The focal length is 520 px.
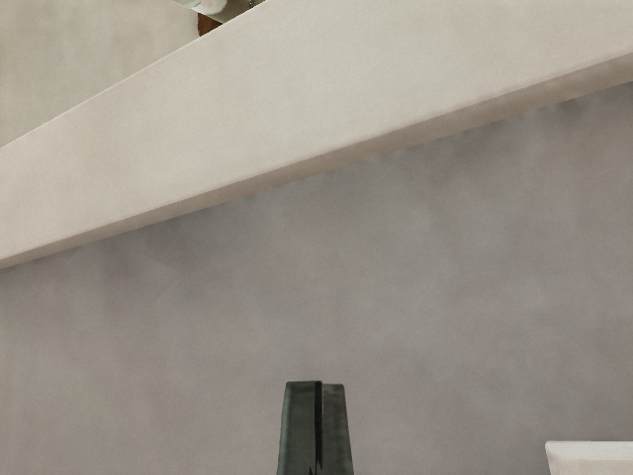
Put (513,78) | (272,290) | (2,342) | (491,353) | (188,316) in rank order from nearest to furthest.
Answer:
(513,78), (491,353), (272,290), (188,316), (2,342)

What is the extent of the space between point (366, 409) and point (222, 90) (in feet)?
0.406

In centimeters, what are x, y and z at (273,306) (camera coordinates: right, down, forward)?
(-1.7, 2.7, 20.5)

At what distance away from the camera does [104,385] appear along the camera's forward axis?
261 mm

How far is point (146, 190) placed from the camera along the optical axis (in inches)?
8.16

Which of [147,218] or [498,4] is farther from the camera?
[147,218]

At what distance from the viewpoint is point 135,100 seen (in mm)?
213

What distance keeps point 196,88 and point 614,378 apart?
0.541ft

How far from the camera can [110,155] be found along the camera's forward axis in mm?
221

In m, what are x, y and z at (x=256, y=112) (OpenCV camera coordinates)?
(-0.020, -0.042, 0.177)

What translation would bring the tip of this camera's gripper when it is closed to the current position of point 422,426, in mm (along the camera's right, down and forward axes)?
(35, 25, 69)

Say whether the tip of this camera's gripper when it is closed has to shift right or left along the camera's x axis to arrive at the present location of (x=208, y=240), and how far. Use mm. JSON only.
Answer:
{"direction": "left", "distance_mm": 46}

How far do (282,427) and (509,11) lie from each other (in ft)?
0.372

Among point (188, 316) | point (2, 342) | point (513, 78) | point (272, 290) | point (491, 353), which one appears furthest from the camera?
point (2, 342)

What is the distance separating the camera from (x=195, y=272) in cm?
22.7

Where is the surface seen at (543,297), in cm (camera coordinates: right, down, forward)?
(6.6, 1.7, 15.3)

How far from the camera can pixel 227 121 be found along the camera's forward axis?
0.604 ft

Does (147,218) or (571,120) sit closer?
(571,120)

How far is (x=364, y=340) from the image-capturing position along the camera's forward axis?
0.604 feet

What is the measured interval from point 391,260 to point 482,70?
69 mm

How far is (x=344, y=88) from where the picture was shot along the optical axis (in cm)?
15.8

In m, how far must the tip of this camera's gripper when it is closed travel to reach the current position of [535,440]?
0.085

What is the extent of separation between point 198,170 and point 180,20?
213 millimetres

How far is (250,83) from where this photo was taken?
17.9 cm

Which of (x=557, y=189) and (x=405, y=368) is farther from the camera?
(x=405, y=368)

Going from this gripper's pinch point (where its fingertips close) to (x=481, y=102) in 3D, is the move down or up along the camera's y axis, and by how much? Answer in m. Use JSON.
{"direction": "up", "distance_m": 0.072}
